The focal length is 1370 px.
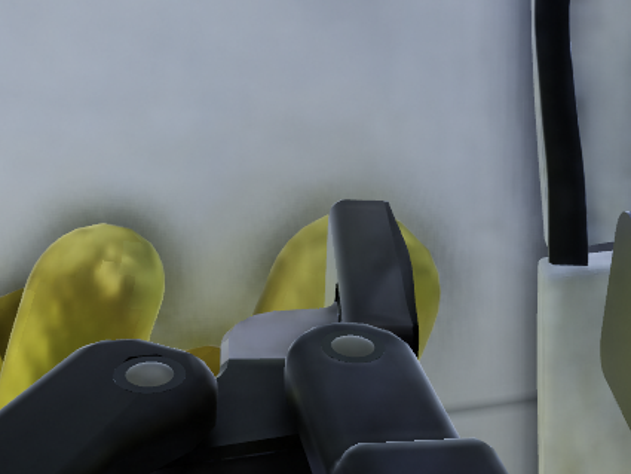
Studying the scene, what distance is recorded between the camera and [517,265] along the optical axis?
0.23 metres

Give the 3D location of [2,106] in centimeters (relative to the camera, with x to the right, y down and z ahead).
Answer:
(-5.0, -2.1, 21.3)

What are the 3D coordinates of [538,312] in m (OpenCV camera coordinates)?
(0.036, 0.012, 0.224)

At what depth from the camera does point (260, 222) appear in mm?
222

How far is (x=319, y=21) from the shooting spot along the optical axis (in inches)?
8.09

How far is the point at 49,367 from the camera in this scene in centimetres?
20.4

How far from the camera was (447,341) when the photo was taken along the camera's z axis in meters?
0.23

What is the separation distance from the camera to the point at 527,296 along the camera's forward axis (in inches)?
8.95

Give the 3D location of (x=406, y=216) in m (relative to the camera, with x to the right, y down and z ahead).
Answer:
(0.014, -0.003, 0.221)

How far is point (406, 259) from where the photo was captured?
14.8 cm

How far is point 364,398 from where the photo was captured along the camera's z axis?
115 millimetres

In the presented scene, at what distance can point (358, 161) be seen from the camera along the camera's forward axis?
216 mm
